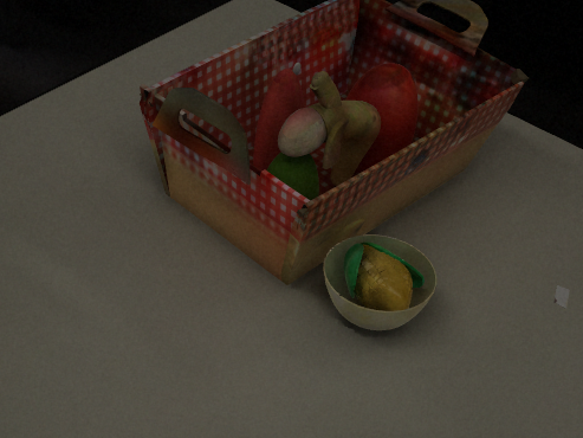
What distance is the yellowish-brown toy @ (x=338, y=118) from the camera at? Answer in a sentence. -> That's 0.874 meters.
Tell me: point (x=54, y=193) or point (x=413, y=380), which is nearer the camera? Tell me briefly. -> Should be point (x=413, y=380).
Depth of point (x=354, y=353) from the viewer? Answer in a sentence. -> Its depth is about 0.839 meters.
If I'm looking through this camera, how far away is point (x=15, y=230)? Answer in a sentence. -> That's 0.910 meters.
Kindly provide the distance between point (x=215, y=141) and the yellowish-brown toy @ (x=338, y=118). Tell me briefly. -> ~0.092 meters
